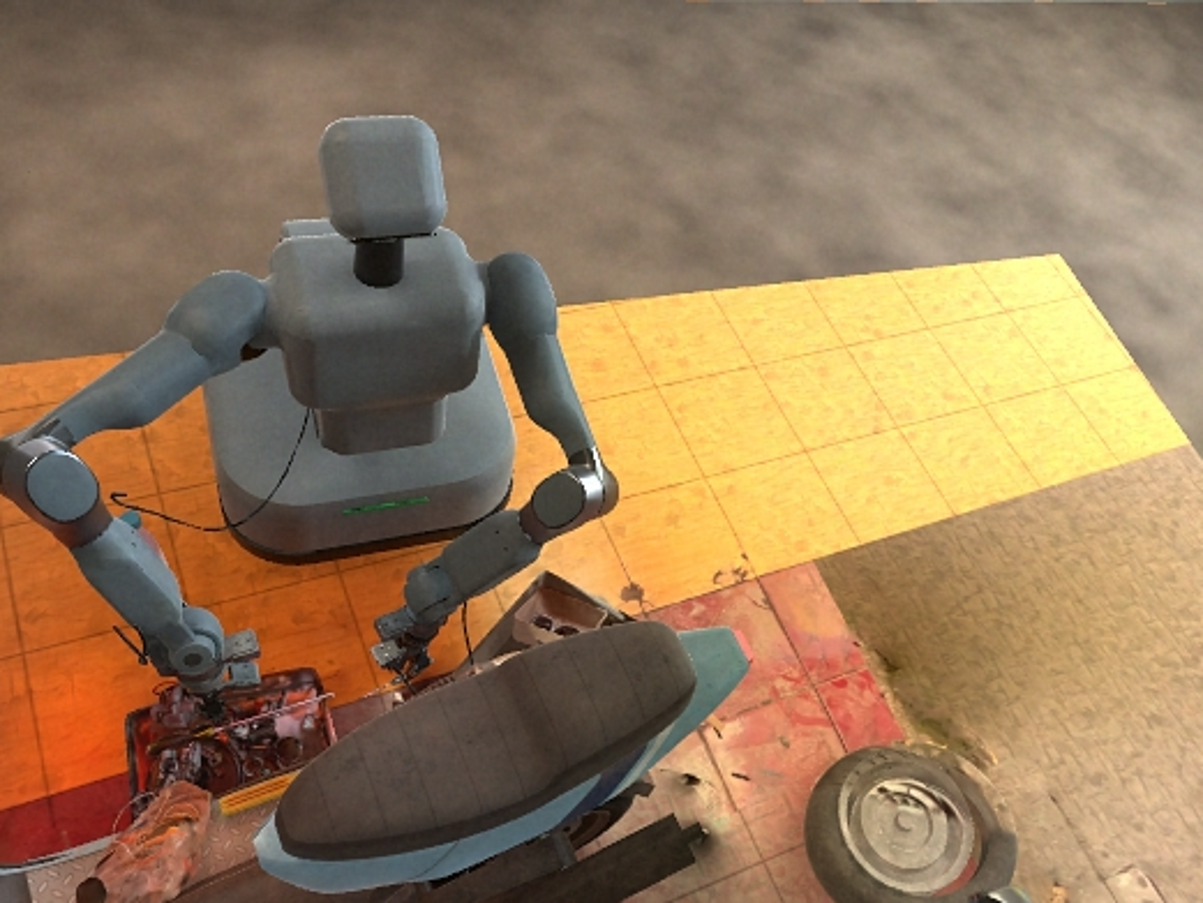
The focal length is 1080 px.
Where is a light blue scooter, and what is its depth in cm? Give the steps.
Position in the image: (636, 684)
Edges: (328, 895), (727, 696)
Apparent span = √((727 - 328)² + (895 - 696)²) = 446 px
True span ≈ 57.2 cm
Depth = focal length × true span / apparent span = 1080 × 57.2 / 446 = 138.5 cm
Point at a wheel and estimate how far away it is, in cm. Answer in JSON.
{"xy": [867, 816], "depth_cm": 209.4}
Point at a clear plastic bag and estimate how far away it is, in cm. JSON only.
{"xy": [162, 839], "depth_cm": 155.3}
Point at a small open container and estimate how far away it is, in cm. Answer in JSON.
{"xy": [573, 610], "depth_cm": 218.1}
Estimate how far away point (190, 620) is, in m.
1.618
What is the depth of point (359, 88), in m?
3.027
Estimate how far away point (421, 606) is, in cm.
183.6
